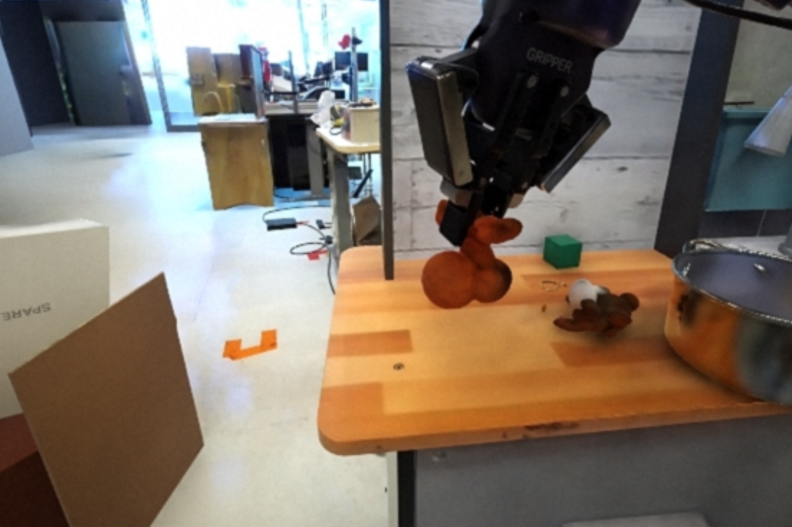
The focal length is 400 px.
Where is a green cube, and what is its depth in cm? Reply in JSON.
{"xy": [556, 254], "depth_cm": 44.5}
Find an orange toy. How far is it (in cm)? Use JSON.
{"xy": [452, 267], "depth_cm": 22.7}
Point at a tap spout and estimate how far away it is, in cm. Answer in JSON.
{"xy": [788, 112], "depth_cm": 41.8}
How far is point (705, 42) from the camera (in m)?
0.42
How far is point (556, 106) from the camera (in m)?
0.22
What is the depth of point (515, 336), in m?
0.33
